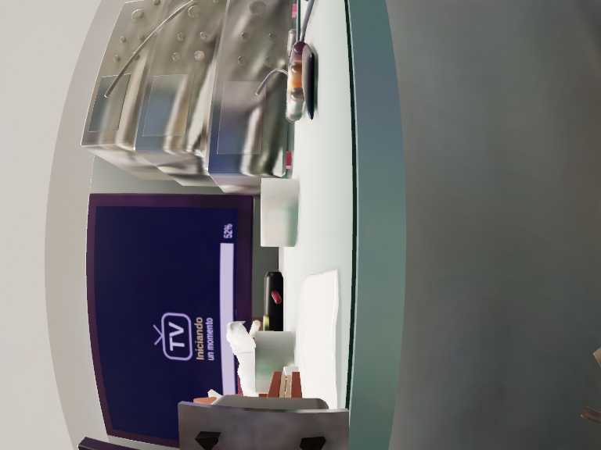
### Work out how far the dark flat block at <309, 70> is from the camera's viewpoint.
9.4 inches

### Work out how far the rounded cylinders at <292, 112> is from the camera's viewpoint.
12.5 inches

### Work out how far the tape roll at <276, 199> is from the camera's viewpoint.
14.0 inches

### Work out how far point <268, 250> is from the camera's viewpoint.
34.4 inches

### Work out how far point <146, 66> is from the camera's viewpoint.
19.6 inches

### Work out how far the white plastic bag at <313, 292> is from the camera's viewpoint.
7.5 inches

